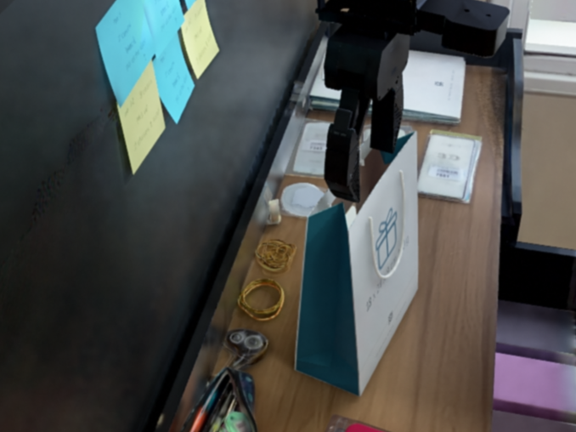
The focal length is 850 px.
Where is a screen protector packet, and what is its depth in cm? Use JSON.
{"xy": [441, 168], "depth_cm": 126.4}
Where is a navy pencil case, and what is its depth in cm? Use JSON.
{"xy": [247, 389], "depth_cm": 93.8}
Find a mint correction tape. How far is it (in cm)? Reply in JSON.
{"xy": [238, 429], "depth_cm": 90.2}
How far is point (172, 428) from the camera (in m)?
0.859
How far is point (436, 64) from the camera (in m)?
1.480
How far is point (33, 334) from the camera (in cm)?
62.3
